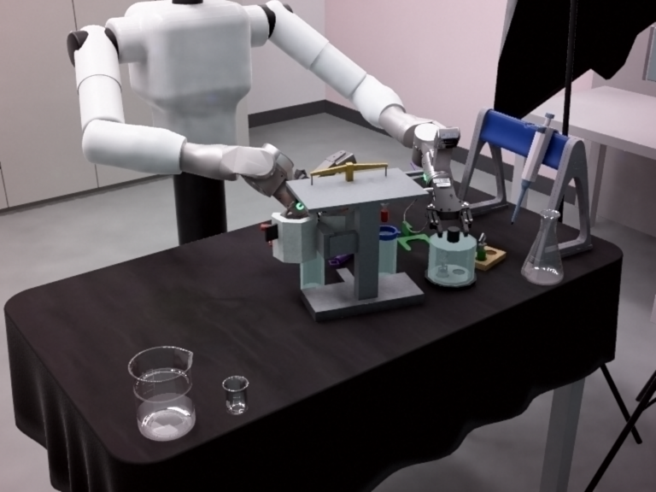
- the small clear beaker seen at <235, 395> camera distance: 1.20 metres
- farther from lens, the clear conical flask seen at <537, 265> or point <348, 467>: the clear conical flask seen at <537, 265>
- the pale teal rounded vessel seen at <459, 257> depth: 1.54 metres
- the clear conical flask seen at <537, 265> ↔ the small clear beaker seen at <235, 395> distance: 0.71 metres
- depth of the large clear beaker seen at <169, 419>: 1.14 metres
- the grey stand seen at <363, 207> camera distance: 1.42 metres
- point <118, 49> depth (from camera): 1.73 metres
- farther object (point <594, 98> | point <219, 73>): point <594, 98>
